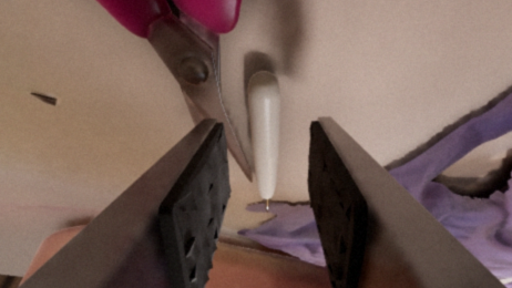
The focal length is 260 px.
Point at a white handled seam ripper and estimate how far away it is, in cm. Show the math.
Position in the image: (264, 150)
Edges: (251, 141), (279, 141)
Span in pixels = 279 − 251 = 28 px
True span ≈ 1.1 cm
Depth = focal length × true span ÷ span in pixels = 260 × 1.1 ÷ 28 = 10.2 cm
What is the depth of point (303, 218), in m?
0.161
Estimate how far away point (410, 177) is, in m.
0.129
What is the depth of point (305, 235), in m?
0.178
